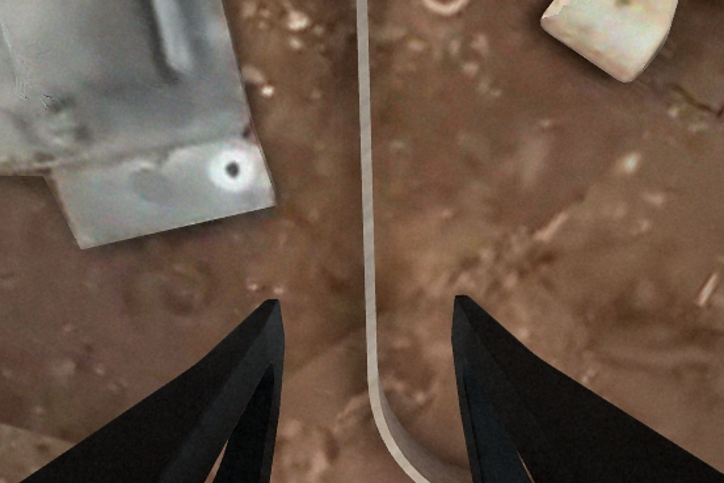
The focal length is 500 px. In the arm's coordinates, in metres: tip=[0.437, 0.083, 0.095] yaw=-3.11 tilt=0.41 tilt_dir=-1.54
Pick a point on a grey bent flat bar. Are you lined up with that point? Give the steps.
Grey bent flat bar: pixel (403, 446)
Going straight down, the gripper lands at: (367, 283)
Offset right in the image ≈ 0.010 m
Offset up in the image ≈ -0.056 m
Image right, in the arm's axes = (cos(yaw), sin(yaw)) = (cos(-3.11), sin(-3.11)) = (-1.000, -0.032)
Image up, in the arm's axes = (-sin(yaw), cos(yaw)) = (0.032, -1.000)
Move = offset right · image right + offset up · image up = 0.010 · (-1.000, -0.032) + (-0.056) · (0.032, -1.000) = (-0.012, 0.056) m
Target = tip + move = (0.437, 0.083) + (-0.012, 0.056) = (0.425, 0.139) m
Length of the move = √((-0.012)² + 0.056²) = 0.057 m
Lined up (within 0.02 m)? 0.057 ≥ 0.02, so no
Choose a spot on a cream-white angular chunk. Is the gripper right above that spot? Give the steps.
Cream-white angular chunk: pixel (619, 30)
Going straight down, the gripper lands at: (367, 283)
Offset right in the image ≈ 0.075 m
Offset up in the image ≈ 0.072 m
Image right, in the arm's axes = (cos(yaw), sin(yaw)) = (cos(-3.11), sin(-3.11)) = (-1.000, -0.032)
Image up, in the arm's axes = (-sin(yaw), cos(yaw)) = (0.032, -1.000)
Move = offset right · image right + offset up · image up = 0.075 · (-1.000, -0.032) + 0.072 · (0.032, -1.000) = (-0.073, -0.074) m
Target = tip + move = (0.437, 0.083) + (-0.073, -0.074) = (0.364, 0.009) m
Length of the move = √((-0.073)² + (-0.074)²) = 0.104 m
Lined up (within 0.02 m)? 0.104 ≥ 0.02, so no
